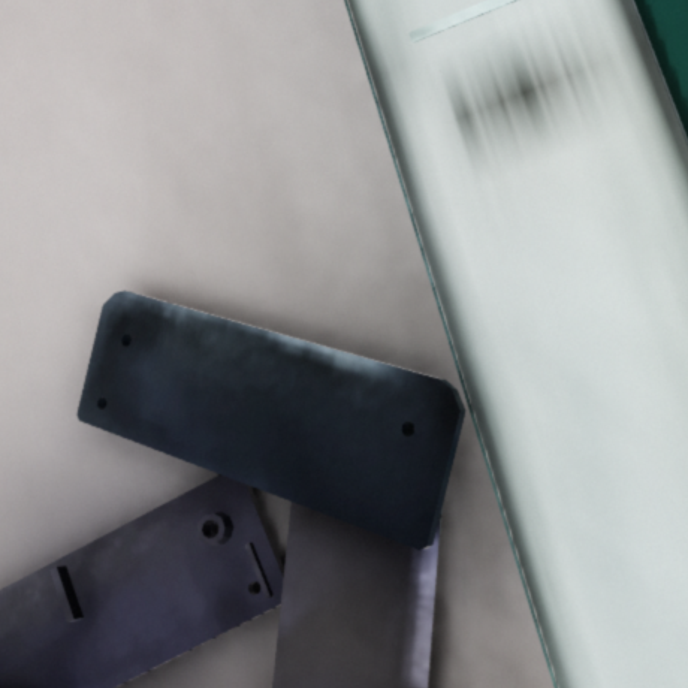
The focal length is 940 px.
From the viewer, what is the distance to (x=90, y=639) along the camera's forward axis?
0.631ft

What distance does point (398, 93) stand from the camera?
6.71 inches

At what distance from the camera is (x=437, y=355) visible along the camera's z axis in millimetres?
181

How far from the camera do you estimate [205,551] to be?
0.19 m

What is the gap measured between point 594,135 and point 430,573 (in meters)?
0.08

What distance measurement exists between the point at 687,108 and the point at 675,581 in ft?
0.31

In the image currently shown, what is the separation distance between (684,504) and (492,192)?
62mm

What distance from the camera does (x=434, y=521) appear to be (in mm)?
152

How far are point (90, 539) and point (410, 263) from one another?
8.6 cm

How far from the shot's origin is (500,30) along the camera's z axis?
0.17 metres

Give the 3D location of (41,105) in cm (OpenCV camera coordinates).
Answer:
(-6.7, -5.4, 22.5)

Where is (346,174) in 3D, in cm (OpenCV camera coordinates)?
(0.1, -3.5, 19.5)

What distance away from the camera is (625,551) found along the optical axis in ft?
0.47

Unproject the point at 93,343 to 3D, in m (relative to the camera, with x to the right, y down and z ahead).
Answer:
(-0.052, 0.000, 0.209)

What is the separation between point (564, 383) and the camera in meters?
0.15

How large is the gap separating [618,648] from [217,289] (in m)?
0.11

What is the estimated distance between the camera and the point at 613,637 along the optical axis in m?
0.14
